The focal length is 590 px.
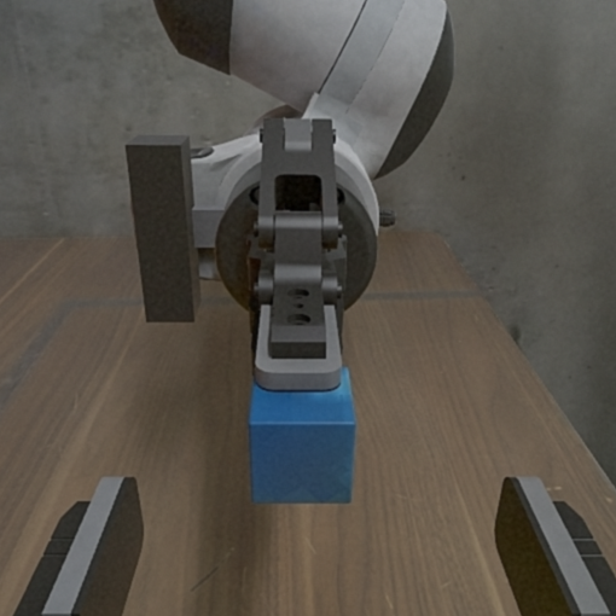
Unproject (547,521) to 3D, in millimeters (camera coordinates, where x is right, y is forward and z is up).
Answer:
(49, 122, -44)

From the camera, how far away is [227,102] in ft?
2.689

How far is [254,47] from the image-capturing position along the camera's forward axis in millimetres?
327

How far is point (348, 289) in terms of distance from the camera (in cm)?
27.5

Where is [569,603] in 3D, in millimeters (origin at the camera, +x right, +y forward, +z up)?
(46, 105, -52)

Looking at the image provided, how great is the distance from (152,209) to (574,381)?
94.0cm

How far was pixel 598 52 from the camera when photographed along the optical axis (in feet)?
2.654

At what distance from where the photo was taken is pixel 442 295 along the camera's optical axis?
2.300 feet

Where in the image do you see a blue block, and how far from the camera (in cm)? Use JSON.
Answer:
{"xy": [320, 434], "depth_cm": 13.9}

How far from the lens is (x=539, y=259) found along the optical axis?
0.934m

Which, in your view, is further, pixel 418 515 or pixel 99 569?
pixel 418 515

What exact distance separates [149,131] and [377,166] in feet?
1.842

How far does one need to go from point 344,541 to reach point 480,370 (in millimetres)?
243

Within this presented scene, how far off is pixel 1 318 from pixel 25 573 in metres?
0.373

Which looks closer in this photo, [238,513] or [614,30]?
[238,513]

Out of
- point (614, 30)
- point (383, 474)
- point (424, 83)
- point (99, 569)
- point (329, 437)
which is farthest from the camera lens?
point (614, 30)

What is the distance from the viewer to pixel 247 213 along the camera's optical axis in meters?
0.258

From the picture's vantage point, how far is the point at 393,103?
338 mm
